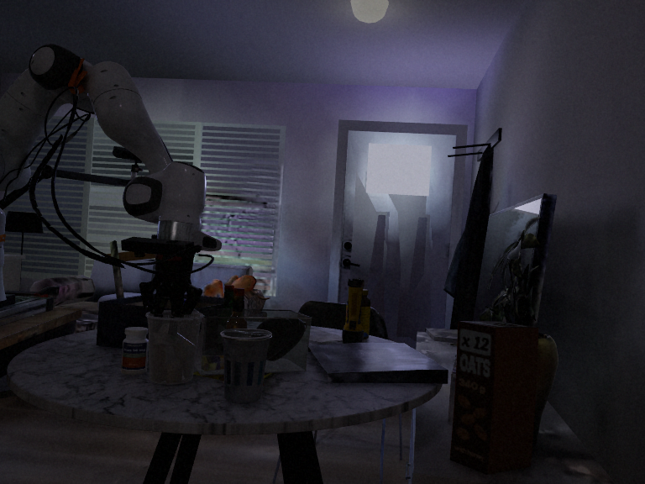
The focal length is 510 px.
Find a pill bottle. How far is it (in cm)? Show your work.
Location: (138, 357)
Edge pixels: (134, 335), (134, 374)
Span in the image = 374 − 335 = 39 px
Actual span ≈ 8.3 cm
Depth = focal length × actual span ÷ span in the image = 510 × 8.3 ÷ 39 = 108.5 cm
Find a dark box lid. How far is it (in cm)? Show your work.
Location: (383, 360)
Edge pixels: (319, 362), (437, 363)
Span in the image = √((437 − 319)² + (363 − 362)²) = 118 px
Actual span ≈ 28.6 cm
Depth = focal length × actual span ÷ span in the image = 510 × 28.6 ÷ 118 = 123.6 cm
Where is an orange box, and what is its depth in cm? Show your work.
Location: (509, 373)
Edge pixels: (490, 473), (499, 321)
Span in the image = √((499 − 490)² + (473 − 321)²) = 152 px
Actual span ≈ 30.4 cm
Depth = focal length × actual span ÷ span in the image = 510 × 30.4 ÷ 152 = 102.0 cm
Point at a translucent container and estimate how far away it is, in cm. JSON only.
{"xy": [172, 367], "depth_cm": 103.0}
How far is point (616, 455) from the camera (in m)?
1.36
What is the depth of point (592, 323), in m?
1.58
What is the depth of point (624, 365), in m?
1.35
